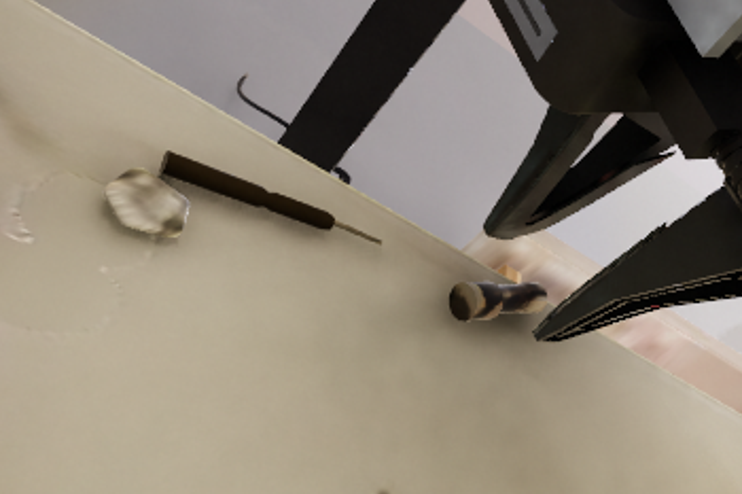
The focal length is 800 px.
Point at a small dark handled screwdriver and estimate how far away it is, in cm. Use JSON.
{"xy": [196, 174], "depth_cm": 20.8}
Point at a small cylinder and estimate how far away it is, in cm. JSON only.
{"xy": [484, 295], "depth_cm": 24.5}
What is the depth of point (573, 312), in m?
0.227
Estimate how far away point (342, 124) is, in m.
0.557
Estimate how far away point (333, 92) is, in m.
0.543
